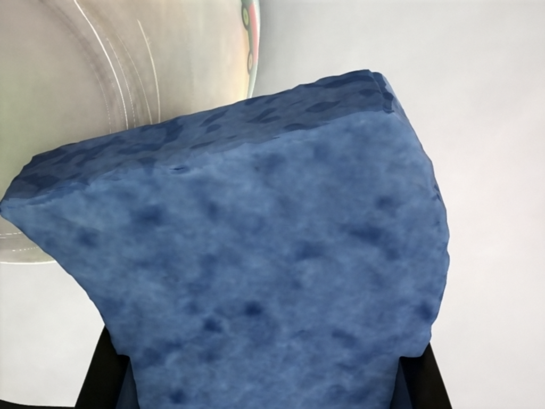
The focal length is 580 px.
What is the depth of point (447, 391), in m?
0.293
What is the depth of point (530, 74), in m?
0.207
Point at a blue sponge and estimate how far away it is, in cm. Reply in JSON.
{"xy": [331, 245], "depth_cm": 9.9}
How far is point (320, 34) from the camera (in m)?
0.202
